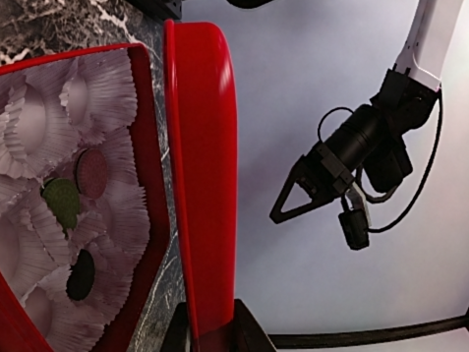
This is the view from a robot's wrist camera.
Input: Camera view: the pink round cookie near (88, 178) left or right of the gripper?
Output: Left.
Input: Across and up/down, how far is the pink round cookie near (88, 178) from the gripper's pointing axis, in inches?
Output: 3.1 in left, 0.4 in down.
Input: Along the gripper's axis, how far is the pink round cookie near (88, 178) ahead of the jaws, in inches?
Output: 5.1 in.
